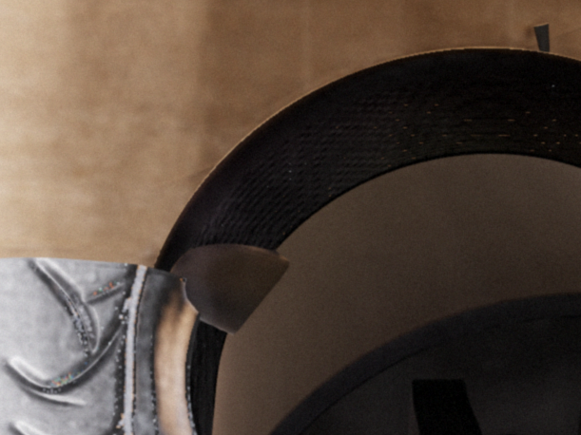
Give me the range from the camera to the surface at (575, 315).
(a) 12.8 centimeters
(b) 21.9 centimeters
(c) 37.4 centimeters
(d) 64.0 centimeters
a
Using depth, how far is the surface at (341, 287) from the surface at (335, 312)?
0.6 centimeters
So how far away from us is the surface at (513, 21) in this picture?
(a) 18.8 centimeters
(b) 34.0 centimeters
(c) 5.7 centimeters
(d) 10.4 centimeters
a
Nearer to camera: the surface at (341, 287), or the surface at (24, 203)?
(a) the surface at (24, 203)
(b) the surface at (341, 287)
b
Out of the surface at (365, 251) and the surface at (203, 87), which one is the farther away?
(a) the surface at (203, 87)
(b) the surface at (365, 251)
a
Where along the depth axis is the surface at (335, 312), counting from the camera?
(a) 14.5 centimeters
(b) 27.7 centimeters
a
